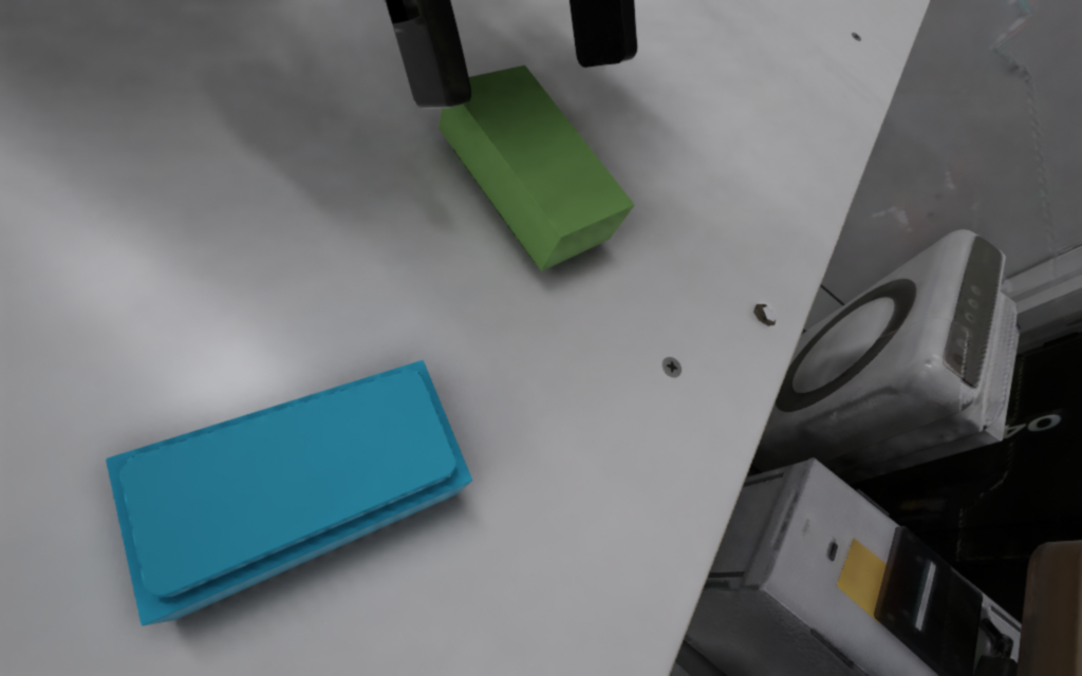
The blue toy brick at (388, 453) has a width of 3.3 centimetres.
Measured in 3D, the distance from the green toy brick at (536, 169) to the blue toy brick at (388, 453) is 9.6 centimetres.
